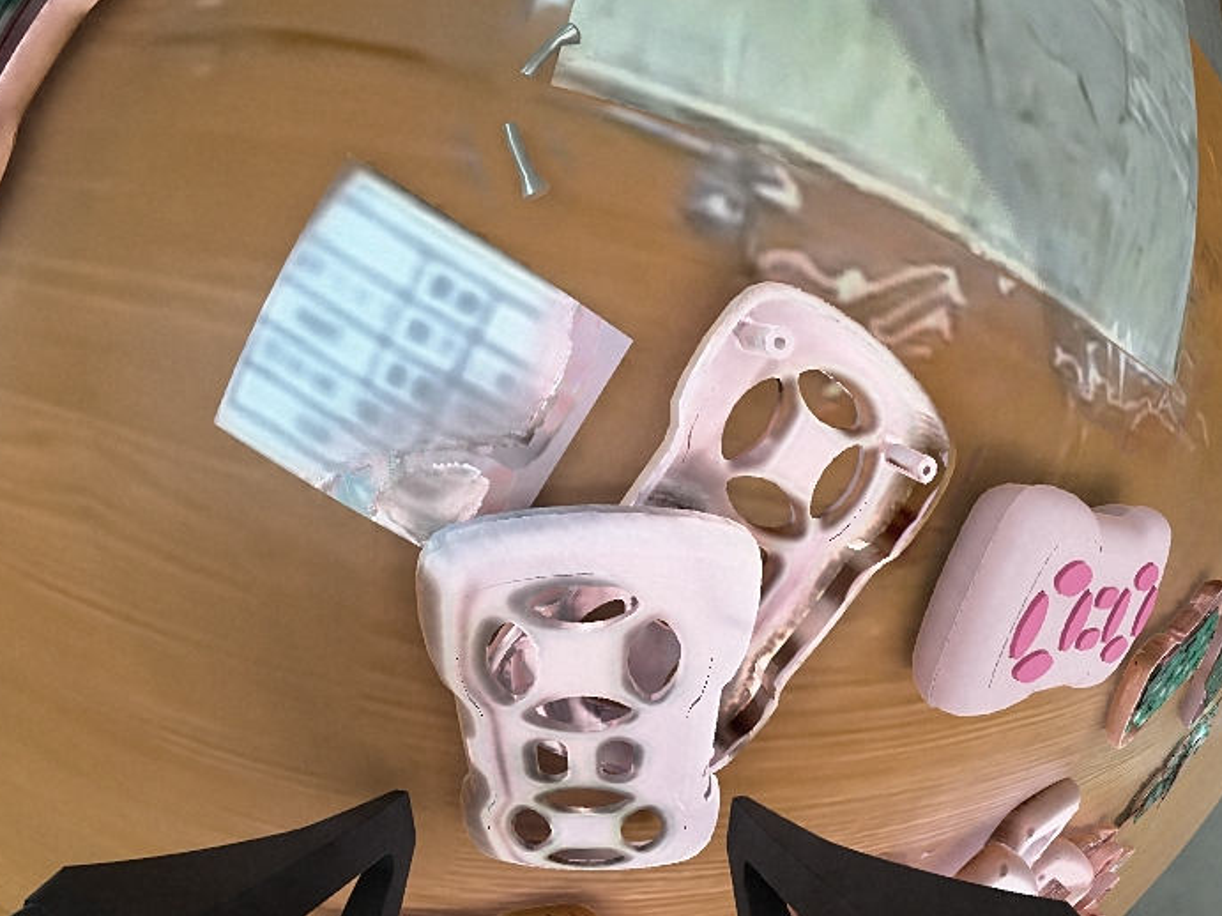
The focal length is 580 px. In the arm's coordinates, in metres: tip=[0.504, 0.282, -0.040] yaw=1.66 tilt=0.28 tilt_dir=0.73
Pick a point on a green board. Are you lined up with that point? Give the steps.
Green board: at (1185, 667)
Spot straight below the gripper: (562, 788)
Gap right in the image ≈ 0.278 m
Gap up in the image ≈ -0.042 m, after correcting for the viewing angle (in raw pixels, the point is above the landing spot)
Image right, in the arm's axes = (cos(yaw), sin(yaw)) = (cos(1.66), sin(1.66)) = (-0.089, 0.996)
Image up, in the arm's axes = (-sin(yaw), cos(yaw)) = (-0.996, -0.089)
Move = gap right × image right + gap up × image up = 0.278 × (-0.089, 0.996) + (-0.042) × (-0.996, -0.089) = (0.017, 0.281) m
Goal = tip + move = (0.504, 0.282) + (0.017, 0.281) = (0.521, 0.563) m
Distance to move = √(0.017² + 0.281²) = 0.282 m
Lined up (within 0.02 m)? 0.282 ≥ 0.02, so no
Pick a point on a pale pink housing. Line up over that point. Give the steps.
Pale pink housing: at (936, 618)
Spot straight below the gripper: (562, 788)
Gap right in the image ≈ 0.080 m
Gap up in the image ≈ 0.037 m
Image right, in the arm's axes = (cos(yaw), sin(yaw)) = (cos(1.66), sin(1.66)) = (-0.089, 0.996)
Image up, in the arm's axes = (-sin(yaw), cos(yaw)) = (-0.996, -0.089)
Move = gap right × image right + gap up × image up = 0.080 × (-0.089, 0.996) + 0.037 × (-0.996, -0.089) = (-0.044, 0.076) m
Goal = tip + move = (0.504, 0.282) + (-0.044, 0.076) = (0.460, 0.358) m
Distance to move = √((-0.044)² + 0.076²) = 0.088 m
Lined up before moving (within 0.02 m)? 0.088 ≥ 0.02, so no
